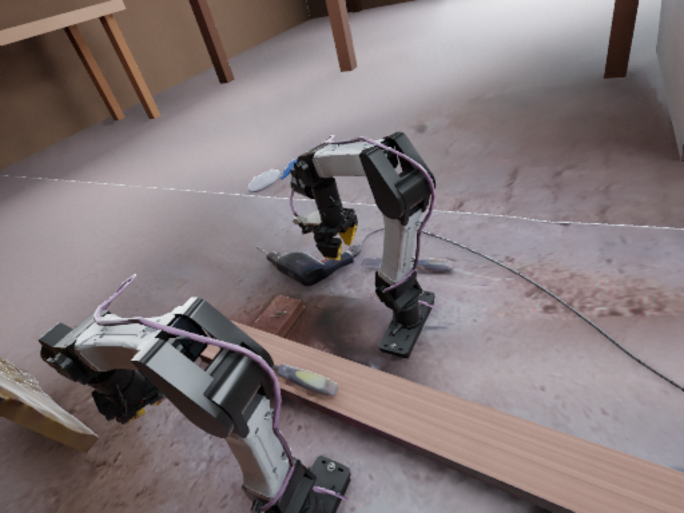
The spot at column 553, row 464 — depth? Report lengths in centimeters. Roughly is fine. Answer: Roughly 63 centimeters.
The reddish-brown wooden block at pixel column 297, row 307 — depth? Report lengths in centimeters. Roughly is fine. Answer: Roughly 110 centimeters.
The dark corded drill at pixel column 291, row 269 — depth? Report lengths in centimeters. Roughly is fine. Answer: Roughly 119 centimeters.
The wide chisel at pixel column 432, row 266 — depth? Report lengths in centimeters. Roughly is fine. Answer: Roughly 111 centimeters.
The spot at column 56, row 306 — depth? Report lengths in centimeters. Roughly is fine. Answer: Roughly 141 centimeters.
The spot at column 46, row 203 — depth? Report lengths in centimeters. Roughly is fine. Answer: Roughly 223 centimeters.
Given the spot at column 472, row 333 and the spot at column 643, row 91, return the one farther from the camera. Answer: The spot at column 643, row 91 is the more distant one.
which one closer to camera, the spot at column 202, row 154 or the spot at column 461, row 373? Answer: The closer one is the spot at column 461, row 373.
